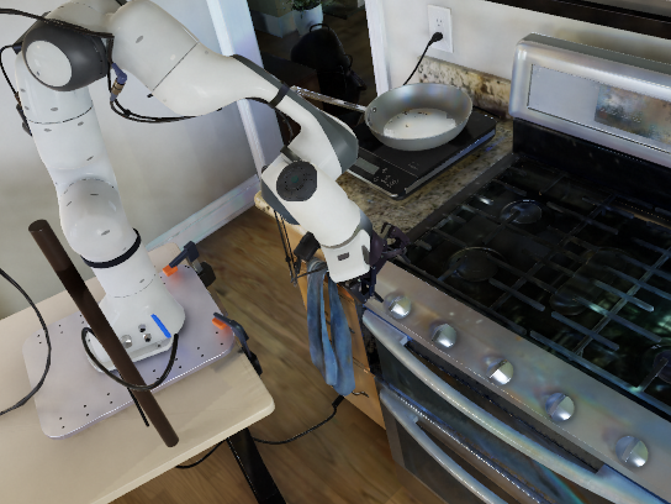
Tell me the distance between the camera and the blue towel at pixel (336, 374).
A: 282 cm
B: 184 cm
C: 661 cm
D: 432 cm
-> B: 184 cm
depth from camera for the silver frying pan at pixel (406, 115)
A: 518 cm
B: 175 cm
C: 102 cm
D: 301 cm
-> B: 175 cm
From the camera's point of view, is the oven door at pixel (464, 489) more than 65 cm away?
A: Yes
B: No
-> A: Yes
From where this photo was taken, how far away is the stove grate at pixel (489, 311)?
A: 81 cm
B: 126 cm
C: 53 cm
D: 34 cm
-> B: 126 cm
